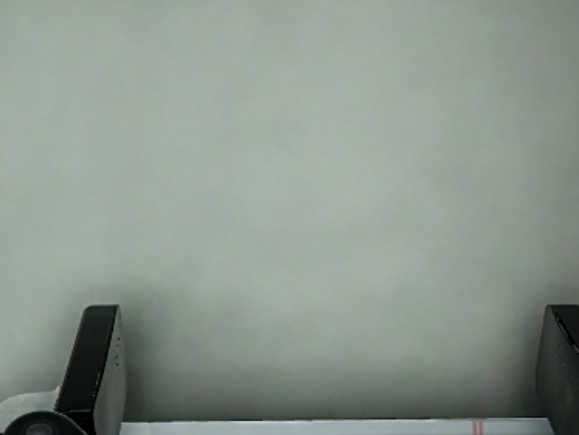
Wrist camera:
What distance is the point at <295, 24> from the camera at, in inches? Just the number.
8.0
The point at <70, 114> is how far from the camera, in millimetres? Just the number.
197
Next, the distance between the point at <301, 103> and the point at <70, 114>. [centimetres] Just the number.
5.1
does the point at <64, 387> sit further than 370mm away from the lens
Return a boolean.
false
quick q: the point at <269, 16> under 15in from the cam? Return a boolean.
true
